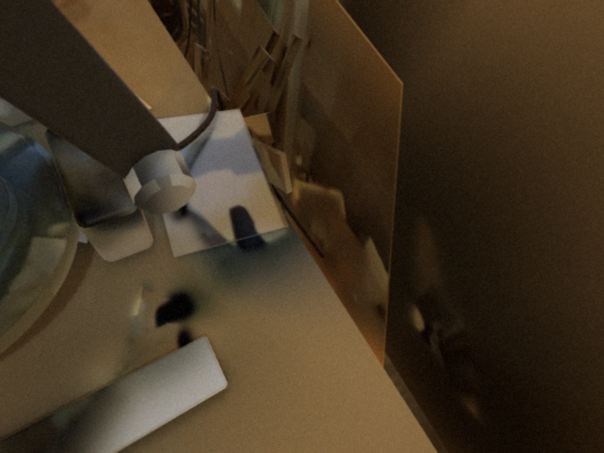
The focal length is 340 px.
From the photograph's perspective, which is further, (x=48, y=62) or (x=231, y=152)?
(x=231, y=152)

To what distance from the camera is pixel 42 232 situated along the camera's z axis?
33.0 centimetres

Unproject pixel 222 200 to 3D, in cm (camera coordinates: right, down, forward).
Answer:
(-11.3, -3.7, 48.2)

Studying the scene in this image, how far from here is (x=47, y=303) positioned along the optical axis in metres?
0.322

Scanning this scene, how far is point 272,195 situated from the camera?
50.3 centimetres

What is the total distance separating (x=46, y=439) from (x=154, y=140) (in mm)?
290

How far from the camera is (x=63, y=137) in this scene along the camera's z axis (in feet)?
0.789

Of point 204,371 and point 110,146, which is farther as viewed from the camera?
point 204,371

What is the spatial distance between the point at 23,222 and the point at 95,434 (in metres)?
0.215

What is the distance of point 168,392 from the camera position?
1.137 ft

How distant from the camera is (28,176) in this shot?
0.350 metres

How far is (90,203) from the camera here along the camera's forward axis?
1.107ft

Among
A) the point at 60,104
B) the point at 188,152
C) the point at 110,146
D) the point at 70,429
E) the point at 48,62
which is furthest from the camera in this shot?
the point at 188,152

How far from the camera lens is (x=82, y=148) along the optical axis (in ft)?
0.842

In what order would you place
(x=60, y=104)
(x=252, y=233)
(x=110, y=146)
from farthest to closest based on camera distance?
(x=252, y=233) > (x=110, y=146) > (x=60, y=104)

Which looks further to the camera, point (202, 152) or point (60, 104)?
point (202, 152)

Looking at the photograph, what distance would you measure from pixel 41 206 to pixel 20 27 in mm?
220

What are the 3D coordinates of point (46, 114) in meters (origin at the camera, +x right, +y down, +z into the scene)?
(-0.164, -0.072, 0.218)

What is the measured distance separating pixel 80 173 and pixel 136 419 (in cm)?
25.3

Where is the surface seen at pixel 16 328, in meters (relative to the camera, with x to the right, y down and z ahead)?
(-0.250, 0.089, 0.297)

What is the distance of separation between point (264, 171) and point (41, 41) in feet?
1.135

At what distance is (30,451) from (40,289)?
0.144 m

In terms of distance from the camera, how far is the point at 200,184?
486 mm
